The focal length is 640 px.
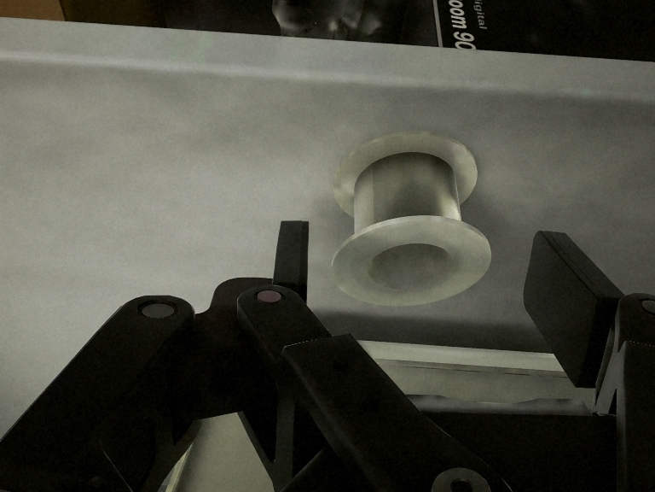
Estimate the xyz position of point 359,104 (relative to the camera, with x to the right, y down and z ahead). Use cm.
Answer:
(0.9, -3.8, 17.3)

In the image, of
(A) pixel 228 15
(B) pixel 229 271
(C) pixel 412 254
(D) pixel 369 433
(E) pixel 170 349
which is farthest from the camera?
(A) pixel 228 15

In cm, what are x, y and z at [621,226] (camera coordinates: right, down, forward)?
(9.9, -0.6, 21.6)

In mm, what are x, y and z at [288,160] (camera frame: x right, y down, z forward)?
(-12, -26, 191)

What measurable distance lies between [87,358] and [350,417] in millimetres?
42

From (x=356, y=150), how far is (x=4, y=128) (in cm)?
10.0

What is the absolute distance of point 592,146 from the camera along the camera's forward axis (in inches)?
7.30

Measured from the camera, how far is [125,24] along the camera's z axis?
0.38 meters

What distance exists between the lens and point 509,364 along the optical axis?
9.74 inches

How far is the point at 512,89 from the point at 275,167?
0.07 metres

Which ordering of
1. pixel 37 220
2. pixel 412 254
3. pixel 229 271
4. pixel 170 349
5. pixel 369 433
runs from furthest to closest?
pixel 229 271
pixel 37 220
pixel 412 254
pixel 170 349
pixel 369 433

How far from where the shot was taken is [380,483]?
0.07 meters

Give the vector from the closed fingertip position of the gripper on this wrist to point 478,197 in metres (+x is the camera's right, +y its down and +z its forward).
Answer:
(0.024, -0.018, 0.036)

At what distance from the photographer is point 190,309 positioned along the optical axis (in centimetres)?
11.1

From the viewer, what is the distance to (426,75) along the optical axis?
169 millimetres

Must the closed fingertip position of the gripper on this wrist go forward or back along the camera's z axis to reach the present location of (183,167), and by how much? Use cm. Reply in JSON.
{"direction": "forward", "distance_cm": 2.6}

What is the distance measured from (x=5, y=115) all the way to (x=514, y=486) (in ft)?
0.53

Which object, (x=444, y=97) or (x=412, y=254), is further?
(x=412, y=254)

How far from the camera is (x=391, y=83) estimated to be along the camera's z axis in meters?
0.17

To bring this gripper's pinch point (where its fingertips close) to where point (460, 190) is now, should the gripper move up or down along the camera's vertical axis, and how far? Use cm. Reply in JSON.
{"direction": "up", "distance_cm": 2.0}

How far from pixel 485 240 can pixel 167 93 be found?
9.2cm

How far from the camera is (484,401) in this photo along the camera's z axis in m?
0.21

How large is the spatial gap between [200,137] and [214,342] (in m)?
0.09

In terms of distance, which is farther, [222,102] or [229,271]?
[229,271]

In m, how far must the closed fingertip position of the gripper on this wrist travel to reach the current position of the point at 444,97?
0.04

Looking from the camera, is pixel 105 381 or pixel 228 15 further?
pixel 228 15

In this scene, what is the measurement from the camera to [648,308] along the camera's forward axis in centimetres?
11.9
